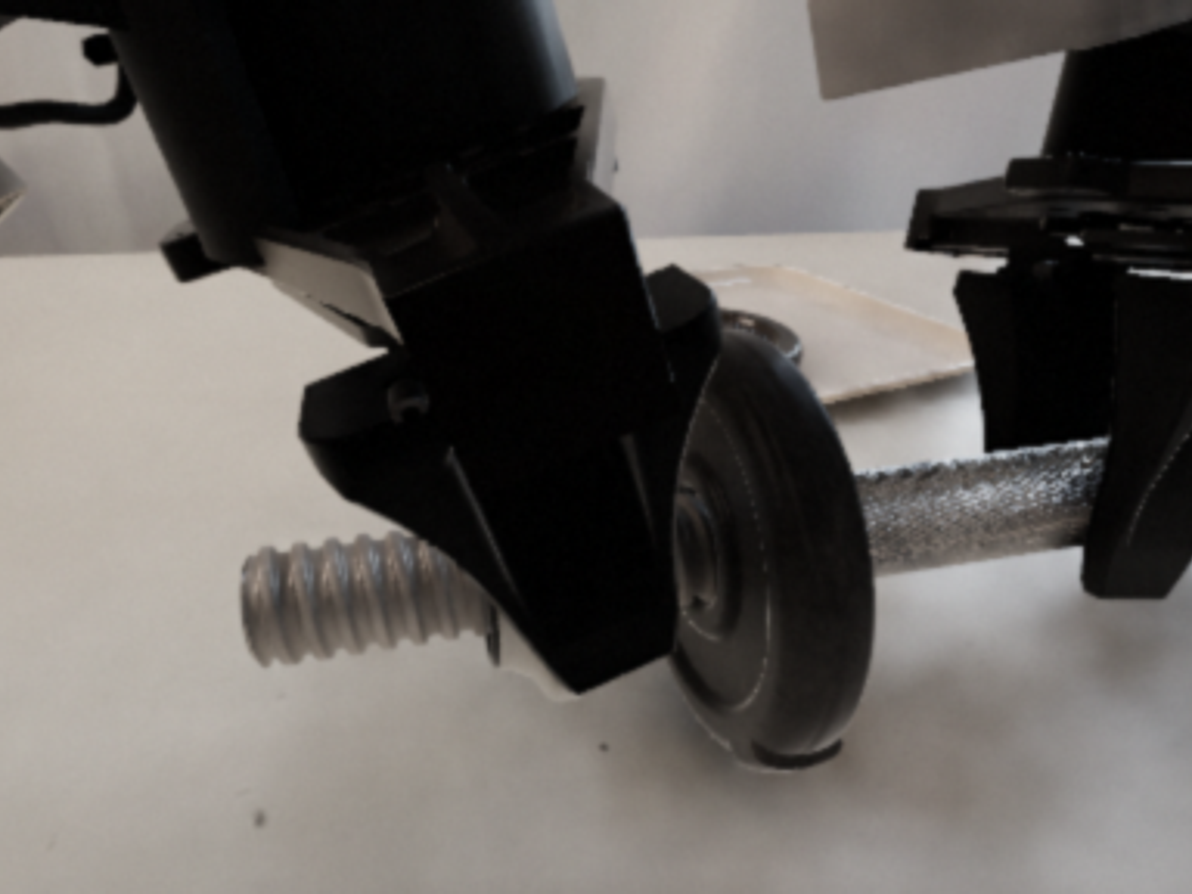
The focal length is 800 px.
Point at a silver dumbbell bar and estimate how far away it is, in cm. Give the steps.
Pixel: (405, 591)
Endpoints: (353, 540), (369, 645)
Size in pixels = √((369 − 353)² + (645 − 540)²) = 106 px
Physical size ≈ 2.1 cm
Depth = focal length × physical size ÷ size in pixels = 800 × 2.1 ÷ 106 = 15.8 cm
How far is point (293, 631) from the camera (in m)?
0.15
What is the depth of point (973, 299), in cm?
20.5
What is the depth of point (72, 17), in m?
0.10
